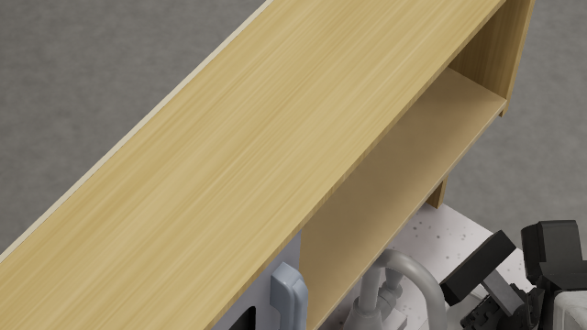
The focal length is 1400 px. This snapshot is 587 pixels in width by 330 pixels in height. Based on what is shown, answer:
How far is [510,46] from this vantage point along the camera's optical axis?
135.9 cm

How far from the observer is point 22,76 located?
8.269 ft

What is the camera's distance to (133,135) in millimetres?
1114

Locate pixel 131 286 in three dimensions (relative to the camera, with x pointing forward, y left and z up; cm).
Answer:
(103.1, 12.0, -9.0)

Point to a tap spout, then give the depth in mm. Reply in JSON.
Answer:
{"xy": [437, 316], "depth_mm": 1374}

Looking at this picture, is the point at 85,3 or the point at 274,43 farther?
the point at 85,3

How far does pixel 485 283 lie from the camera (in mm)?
1411

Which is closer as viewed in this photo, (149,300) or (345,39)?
(149,300)

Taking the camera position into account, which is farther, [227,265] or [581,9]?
[581,9]

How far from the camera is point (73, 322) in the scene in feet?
3.319

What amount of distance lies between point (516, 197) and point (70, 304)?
1483mm

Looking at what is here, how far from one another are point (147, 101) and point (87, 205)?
4.708ft

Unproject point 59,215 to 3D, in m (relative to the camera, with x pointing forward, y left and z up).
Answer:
(1.066, 0.179, -0.039)

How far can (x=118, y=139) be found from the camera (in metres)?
2.443

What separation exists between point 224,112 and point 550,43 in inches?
62.38

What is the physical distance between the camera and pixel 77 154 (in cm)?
242.1

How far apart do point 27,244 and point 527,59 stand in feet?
5.514

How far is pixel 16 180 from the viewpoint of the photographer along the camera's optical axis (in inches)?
93.90
